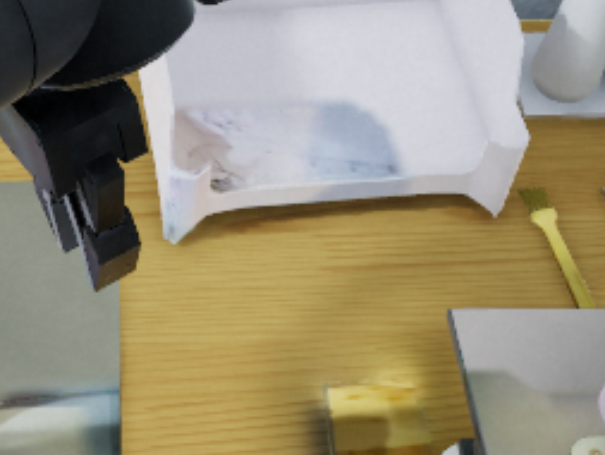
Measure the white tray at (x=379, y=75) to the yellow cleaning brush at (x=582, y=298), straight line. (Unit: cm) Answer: Approximately 21.7 cm.
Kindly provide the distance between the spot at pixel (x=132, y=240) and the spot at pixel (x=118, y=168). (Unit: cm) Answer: Around 6.3 cm.
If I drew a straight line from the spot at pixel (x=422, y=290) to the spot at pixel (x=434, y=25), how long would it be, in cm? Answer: The distance is about 23.0 cm.
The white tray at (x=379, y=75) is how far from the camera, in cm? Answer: Roughly 103.1 cm.
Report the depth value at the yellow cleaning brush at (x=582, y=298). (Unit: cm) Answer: About 96.6 cm from the camera.
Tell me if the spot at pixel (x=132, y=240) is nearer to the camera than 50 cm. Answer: no
